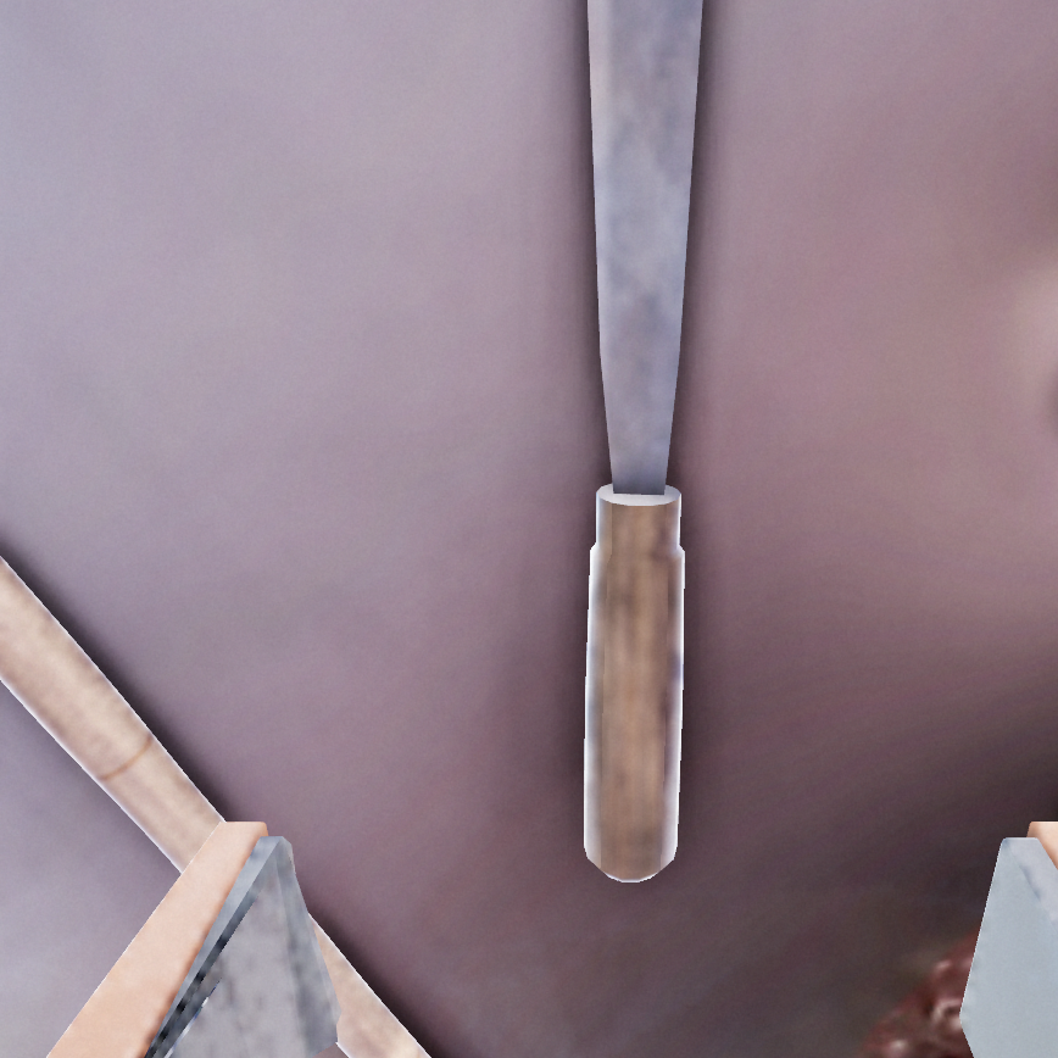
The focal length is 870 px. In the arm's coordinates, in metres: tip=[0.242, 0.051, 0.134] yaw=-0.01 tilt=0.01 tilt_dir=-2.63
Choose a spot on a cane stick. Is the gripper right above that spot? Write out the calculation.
Cane stick: pixel (88, 735)
Spot straight below the gripper: (636, 466)
Error right in the picture ≈ -0.158 m
Error up in the picture ≈ -0.079 m
Picture right, in the arm's axes = (cos(yaw), sin(yaw)) = (cos(-0.01), sin(-0.01)) = (1.000, -0.010)
Picture up, in the arm's axes = (-sin(yaw), cos(yaw)) = (0.010, 1.000)
Move = error right * picture right + error up * picture up = -0.158 * (1.000, -0.010) + (-0.079) * (0.010, 1.000) = (-0.159, -0.077) m
Goal = tip + move = (0.242, 0.051) + (-0.159, -0.077) = (0.083, -0.026) m
Distance to move = sqrt((-0.159)^2 + (-0.077)^2) = 0.177 m
Lined up (within 0.02 m)? 0.177 >= 0.02, so no
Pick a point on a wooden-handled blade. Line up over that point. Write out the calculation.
Wooden-handled blade: pixel (639, 745)
Spot straight below the gripper: (636, 466)
Error right in the picture ≈ 0.001 m
Error up in the picture ≈ -0.075 m
Picture right, in the arm's axes = (cos(yaw), sin(yaw)) = (cos(-0.01), sin(-0.01)) = (1.000, -0.010)
Picture up, in the arm's axes = (-sin(yaw), cos(yaw)) = (0.010, 1.000)
Move = error right * picture right + error up * picture up = 0.001 * (1.000, -0.010) + (-0.075) * (0.010, 1.000) = (0.000, -0.075) m
Goal = tip + move = (0.242, 0.051) + (0.000, -0.075) = (0.242, -0.024) m
Distance to move = sqrt(0.000^2 + (-0.075)^2) = 0.075 m
Lined up already (within 0.02 m)? 0.075 >= 0.02, so no
